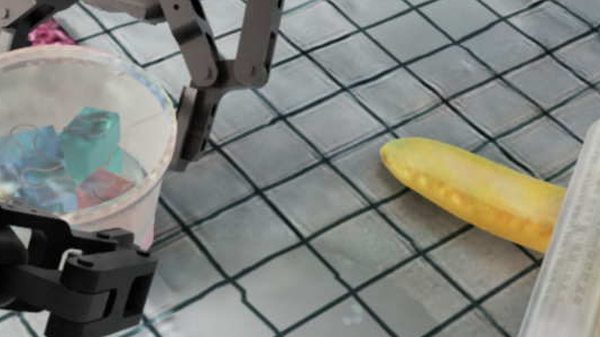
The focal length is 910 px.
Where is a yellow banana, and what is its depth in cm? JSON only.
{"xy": [486, 189], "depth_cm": 46.4}
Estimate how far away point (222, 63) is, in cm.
39.7
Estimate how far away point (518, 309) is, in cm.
45.1
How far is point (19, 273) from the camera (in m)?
0.28
